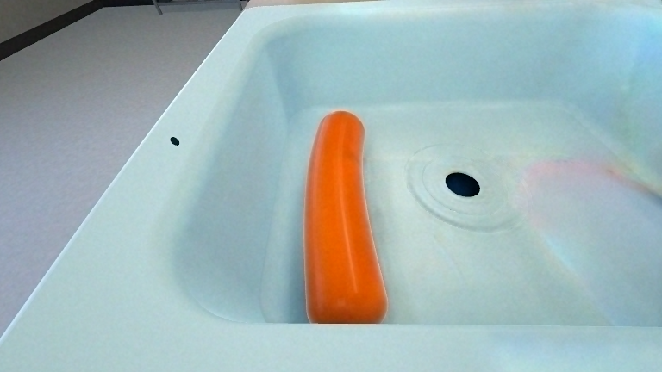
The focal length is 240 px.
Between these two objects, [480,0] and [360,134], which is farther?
[480,0]

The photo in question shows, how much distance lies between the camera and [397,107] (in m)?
0.18

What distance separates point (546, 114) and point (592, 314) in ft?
0.44

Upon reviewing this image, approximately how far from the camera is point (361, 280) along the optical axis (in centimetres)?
7.4

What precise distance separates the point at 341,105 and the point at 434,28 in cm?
7.3

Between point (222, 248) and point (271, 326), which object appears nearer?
point (271, 326)

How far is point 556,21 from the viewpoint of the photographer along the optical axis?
0.465ft

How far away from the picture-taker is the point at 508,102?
0.18m

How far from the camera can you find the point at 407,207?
12.4 cm

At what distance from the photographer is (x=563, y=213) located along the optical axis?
0.12 m

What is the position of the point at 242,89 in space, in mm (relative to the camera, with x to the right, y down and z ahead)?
(-35, -39, 97)

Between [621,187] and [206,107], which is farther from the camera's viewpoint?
[621,187]

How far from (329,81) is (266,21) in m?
0.05

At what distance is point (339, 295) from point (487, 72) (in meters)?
0.18

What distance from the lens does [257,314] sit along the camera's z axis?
0.276ft

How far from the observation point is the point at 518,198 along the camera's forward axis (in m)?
0.13

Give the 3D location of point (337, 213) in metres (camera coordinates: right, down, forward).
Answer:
(0.002, 0.010, 0.089)
